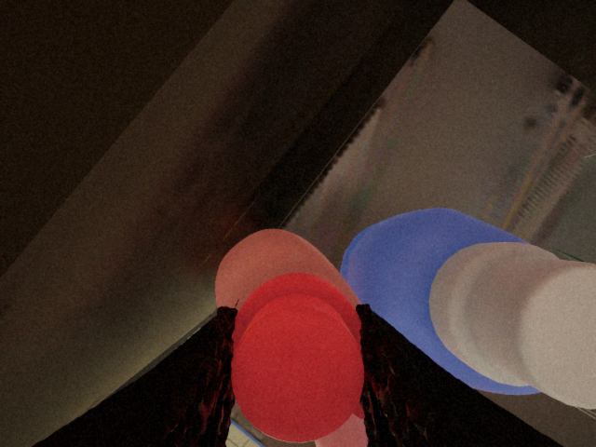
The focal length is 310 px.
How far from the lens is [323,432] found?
0.064 m

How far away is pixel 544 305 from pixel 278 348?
0.075 metres

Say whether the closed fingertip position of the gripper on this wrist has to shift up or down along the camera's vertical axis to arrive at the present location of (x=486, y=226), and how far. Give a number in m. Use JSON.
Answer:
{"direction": "up", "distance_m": 0.028}

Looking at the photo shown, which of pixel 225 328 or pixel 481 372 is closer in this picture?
pixel 225 328

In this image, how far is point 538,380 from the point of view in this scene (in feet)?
0.279

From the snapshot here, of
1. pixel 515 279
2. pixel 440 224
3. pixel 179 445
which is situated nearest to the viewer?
pixel 179 445

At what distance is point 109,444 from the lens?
1.45 inches

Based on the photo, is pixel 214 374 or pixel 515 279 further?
pixel 515 279

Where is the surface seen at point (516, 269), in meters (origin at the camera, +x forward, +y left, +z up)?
(0.099, -0.070, -0.015)

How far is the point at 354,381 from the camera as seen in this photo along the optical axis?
2.52 inches

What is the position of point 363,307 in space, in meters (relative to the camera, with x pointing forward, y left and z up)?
(0.081, -0.017, -0.022)

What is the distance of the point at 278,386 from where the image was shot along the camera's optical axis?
0.063 m

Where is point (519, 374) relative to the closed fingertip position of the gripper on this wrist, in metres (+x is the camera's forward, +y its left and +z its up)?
(0.003, -0.065, -0.015)

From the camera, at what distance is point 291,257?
0.098 meters

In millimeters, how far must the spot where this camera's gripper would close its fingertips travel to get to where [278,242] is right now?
27

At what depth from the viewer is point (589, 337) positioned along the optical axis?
0.280ft

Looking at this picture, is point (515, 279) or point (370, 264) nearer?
point (515, 279)

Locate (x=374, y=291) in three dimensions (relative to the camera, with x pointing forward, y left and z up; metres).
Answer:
(0.146, -0.036, -0.032)

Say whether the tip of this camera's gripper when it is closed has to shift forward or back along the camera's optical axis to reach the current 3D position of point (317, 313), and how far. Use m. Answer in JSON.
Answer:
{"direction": "back", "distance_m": 0.024}

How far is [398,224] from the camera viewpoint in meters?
0.154

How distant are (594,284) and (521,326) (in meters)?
0.024

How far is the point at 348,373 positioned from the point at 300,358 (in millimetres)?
10

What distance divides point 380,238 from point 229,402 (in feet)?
0.349

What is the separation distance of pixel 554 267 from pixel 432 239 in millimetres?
52

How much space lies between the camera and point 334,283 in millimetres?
97

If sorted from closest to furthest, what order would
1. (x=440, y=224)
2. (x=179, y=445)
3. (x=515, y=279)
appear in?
(x=179, y=445) < (x=515, y=279) < (x=440, y=224)

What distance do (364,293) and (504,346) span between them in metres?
0.068
